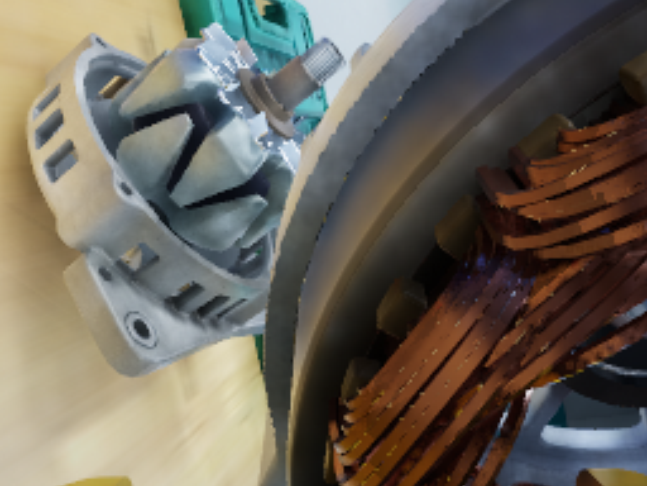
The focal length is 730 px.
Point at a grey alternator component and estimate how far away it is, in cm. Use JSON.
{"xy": [125, 196], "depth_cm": 27.2}
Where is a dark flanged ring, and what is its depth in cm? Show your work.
Pixel: (276, 120)
Opposite edges: (244, 68), (290, 138)
Size in pixels = sqrt((290 - 244)^2 + (138 - 68)^2) = 84 px
Actual size ≈ 3.9 cm
Distance from the camera = focal length * actual size / size in pixels = 730 * 3.9 / 84 = 33.9 cm
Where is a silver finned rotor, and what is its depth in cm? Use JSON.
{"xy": [241, 54], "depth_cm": 34.2}
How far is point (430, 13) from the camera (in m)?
0.079
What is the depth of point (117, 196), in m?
0.270
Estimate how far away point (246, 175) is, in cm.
29.4
